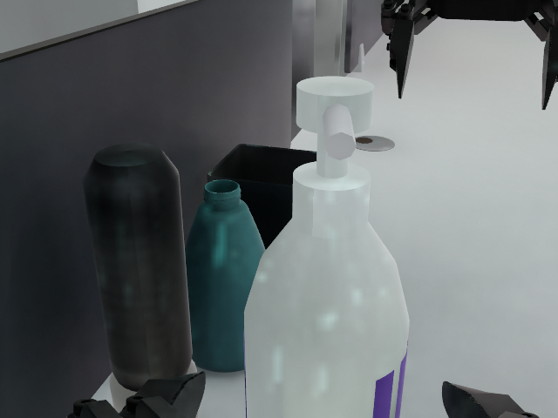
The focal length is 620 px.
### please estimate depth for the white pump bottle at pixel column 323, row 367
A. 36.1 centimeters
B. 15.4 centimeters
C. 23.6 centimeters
C

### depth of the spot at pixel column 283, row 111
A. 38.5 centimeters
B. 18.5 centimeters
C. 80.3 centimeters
C

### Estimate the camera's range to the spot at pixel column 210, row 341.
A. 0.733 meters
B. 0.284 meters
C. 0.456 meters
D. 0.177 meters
C

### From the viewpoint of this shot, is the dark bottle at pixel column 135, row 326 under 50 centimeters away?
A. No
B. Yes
B

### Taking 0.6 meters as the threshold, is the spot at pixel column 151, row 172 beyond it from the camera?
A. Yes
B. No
B

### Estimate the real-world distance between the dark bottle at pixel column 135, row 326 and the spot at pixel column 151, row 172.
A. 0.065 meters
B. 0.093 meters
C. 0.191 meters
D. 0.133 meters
B

